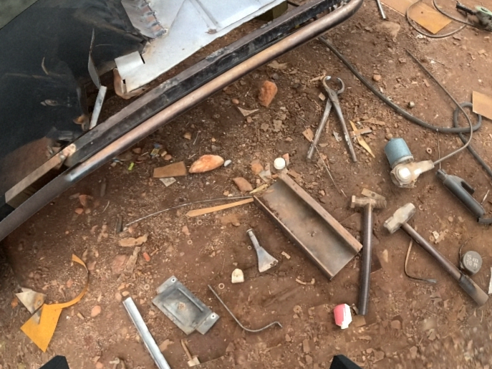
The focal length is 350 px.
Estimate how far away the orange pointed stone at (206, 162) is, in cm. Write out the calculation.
True size ≈ 10.5 cm
Endpoints: (189, 168), (221, 158)
Apparent size = √((221 - 189)² + (168 - 158)²) = 34 px
Depth = focal length · true size / apparent size = 350 · 10.5 / 34 = 108.1 cm
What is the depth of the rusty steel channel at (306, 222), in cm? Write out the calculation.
True size ≈ 12.4 cm
Endpoints: (290, 239), (322, 207)
Apparent size = √((322 - 290)² + (239 - 207)²) = 45 px
Depth = focal length · true size / apparent size = 350 · 12.4 / 45 = 96.4 cm
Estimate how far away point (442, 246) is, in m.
0.811
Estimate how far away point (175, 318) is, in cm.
90.7
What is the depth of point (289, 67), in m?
1.272
